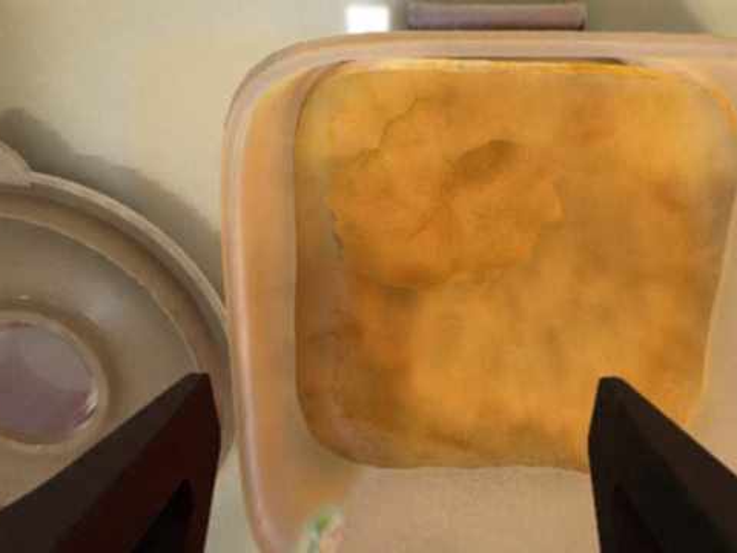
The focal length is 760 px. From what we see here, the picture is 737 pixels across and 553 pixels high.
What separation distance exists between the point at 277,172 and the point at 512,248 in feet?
0.170

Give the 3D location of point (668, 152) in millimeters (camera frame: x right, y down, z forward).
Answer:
(62, -25, 152)

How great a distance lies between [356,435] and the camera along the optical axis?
18.0cm

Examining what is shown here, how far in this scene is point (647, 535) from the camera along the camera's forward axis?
9.6 cm

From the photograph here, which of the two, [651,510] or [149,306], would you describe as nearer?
[651,510]

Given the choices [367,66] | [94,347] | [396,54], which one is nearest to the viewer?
[396,54]

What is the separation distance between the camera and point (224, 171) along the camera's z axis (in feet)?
0.401

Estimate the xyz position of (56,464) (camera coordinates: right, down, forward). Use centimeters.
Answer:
(-10.8, 6.5, 27.0)

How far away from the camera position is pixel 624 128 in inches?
5.92

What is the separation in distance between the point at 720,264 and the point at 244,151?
0.104 m

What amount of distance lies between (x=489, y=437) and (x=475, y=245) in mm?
51

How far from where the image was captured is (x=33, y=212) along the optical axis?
0.721ft

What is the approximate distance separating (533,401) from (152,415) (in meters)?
0.110

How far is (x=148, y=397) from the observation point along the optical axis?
25.8 centimetres

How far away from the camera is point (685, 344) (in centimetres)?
16.9

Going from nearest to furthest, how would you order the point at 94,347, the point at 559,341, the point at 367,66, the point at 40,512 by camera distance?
the point at 40,512 → the point at 367,66 → the point at 559,341 → the point at 94,347

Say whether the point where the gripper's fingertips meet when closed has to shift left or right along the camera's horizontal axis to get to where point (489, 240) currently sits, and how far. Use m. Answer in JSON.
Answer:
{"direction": "right", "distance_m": 0.020}

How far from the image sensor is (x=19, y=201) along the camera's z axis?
0.225 meters

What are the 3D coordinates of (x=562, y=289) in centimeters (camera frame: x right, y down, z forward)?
(4.6, 0.3, 17.6)

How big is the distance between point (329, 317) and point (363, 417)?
0.083ft

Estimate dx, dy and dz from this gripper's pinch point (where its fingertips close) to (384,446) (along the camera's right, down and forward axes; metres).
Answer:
(-0.001, 0.022, 0.071)

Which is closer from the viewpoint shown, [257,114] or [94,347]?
[257,114]

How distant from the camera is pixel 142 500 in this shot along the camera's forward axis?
0.084 m

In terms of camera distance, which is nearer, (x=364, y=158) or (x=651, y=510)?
(x=651, y=510)

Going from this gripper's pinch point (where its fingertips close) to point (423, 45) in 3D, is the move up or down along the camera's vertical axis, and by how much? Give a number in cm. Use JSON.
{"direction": "up", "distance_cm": 5.4}

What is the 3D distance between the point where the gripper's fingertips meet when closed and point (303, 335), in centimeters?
6.6

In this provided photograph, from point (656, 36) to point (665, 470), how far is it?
0.070 metres
